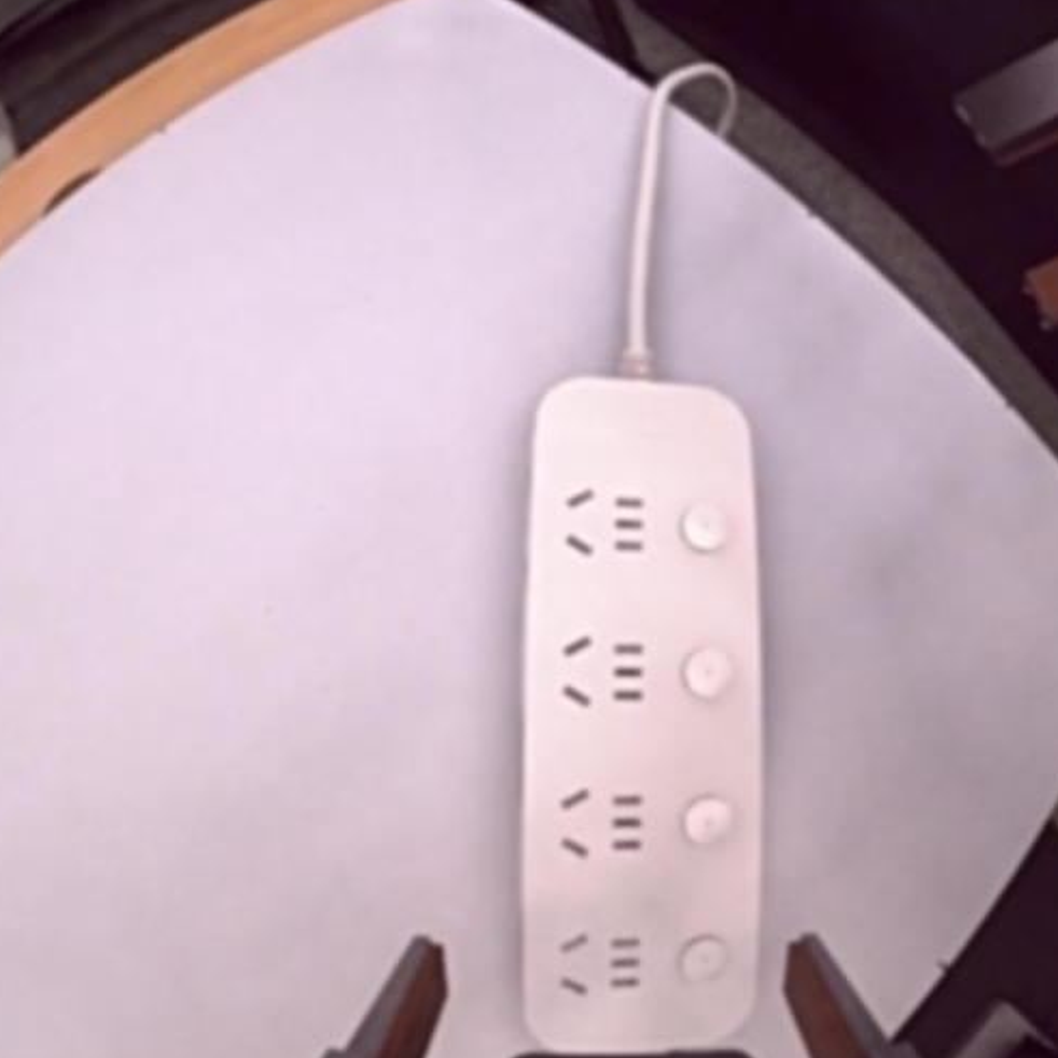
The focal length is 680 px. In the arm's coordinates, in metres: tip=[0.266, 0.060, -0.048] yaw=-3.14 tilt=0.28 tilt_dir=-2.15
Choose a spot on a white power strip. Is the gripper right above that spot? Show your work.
White power strip: at (647, 647)
Where the gripper would land: (591, 923)
Gap right in the picture ≈ 0.015 m
Gap up in the picture ≈ 0.078 m
Picture right, in the arm's axes = (cos(yaw), sin(yaw)) = (cos(-3.14), sin(-3.14)) = (-1.000, -0.002)
Picture up, in the arm's axes = (-sin(yaw), cos(yaw)) = (0.002, -1.000)
Move = gap right × picture right + gap up × picture up = 0.015 × (-1.000, -0.002) + 0.078 × (0.002, -1.000) = (-0.015, -0.078) m
New position = tip + move = (0.266, 0.060) + (-0.015, -0.078) = (0.251, -0.018) m
Length of the move = √((-0.015)² + (-0.078)²) = 0.079 m
Lined up (within 0.02 m)? 0.079 ≥ 0.02, so no
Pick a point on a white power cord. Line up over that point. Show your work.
White power cord: at (653, 136)
Where the gripper would land: (591, 923)
Gap right in the picture ≈ 0.025 m
Gap up in the picture ≈ 0.286 m
Picture right, in the arm's axes = (cos(yaw), sin(yaw)) = (cos(-3.14), sin(-3.14)) = (-1.000, -0.002)
Picture up, in the arm's axes = (-sin(yaw), cos(yaw)) = (0.002, -1.000)
Move = gap right × picture right + gap up × picture up = 0.025 × (-1.000, -0.002) + 0.286 × (0.002, -1.000) = (-0.024, -0.286) m
New position = tip + move = (0.266, 0.060) + (-0.024, -0.286) = (0.242, -0.226) m
Length of the move = √((-0.024)² + (-0.286)²) = 0.287 m
Lined up before moving (within 0.02 m)? 0.287 ≥ 0.02, so no
